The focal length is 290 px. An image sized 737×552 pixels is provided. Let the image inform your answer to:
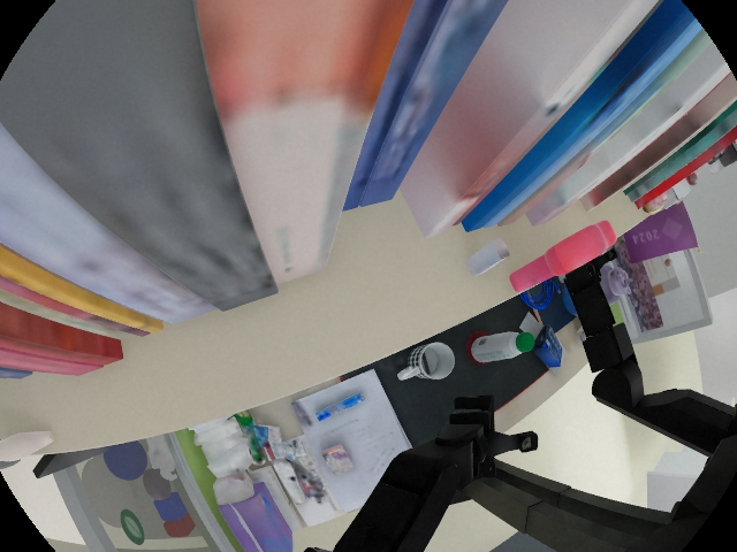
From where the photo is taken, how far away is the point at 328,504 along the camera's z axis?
1.668 ft

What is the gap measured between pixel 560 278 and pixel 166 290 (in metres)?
1.00

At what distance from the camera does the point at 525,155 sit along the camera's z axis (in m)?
0.12

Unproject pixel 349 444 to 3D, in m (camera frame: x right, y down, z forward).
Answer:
(-0.042, 0.372, 0.559)

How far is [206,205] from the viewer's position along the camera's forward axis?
0.06 meters

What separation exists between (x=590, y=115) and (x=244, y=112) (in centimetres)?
12.8

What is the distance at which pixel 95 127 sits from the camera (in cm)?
2.7

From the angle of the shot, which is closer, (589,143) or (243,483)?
(589,143)

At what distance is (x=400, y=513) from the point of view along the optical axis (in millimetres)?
215

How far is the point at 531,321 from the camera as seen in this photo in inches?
28.97

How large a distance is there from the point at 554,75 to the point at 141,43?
0.367 feet

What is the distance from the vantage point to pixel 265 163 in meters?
0.07

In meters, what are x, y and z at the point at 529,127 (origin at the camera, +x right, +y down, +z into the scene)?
(0.062, -0.057, 0.088)

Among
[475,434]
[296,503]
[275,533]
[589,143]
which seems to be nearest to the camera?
[589,143]

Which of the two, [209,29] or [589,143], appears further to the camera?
[589,143]

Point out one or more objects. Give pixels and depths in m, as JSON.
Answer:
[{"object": "white eraser", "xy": [491, 251], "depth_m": 0.153}, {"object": "blue book", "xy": [608, 117], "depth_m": 0.085}]

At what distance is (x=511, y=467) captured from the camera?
0.63m

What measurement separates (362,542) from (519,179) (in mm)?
335
